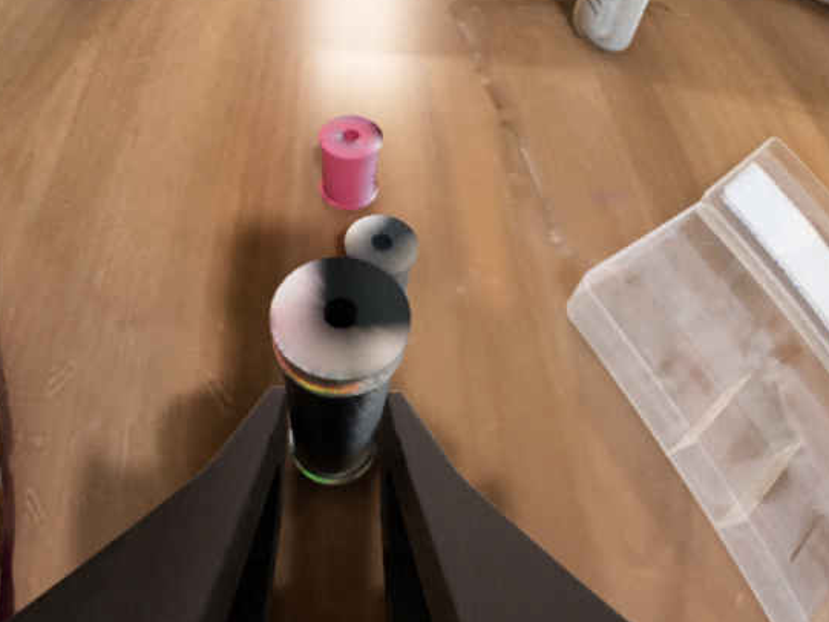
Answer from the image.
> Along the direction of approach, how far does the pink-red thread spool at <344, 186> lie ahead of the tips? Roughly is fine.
7 cm.
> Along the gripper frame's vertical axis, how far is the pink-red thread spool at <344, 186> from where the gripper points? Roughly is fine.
Up by 2 cm.
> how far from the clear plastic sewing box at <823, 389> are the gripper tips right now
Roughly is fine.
16 cm.
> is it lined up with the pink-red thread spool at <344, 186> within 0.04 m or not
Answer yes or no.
Yes.
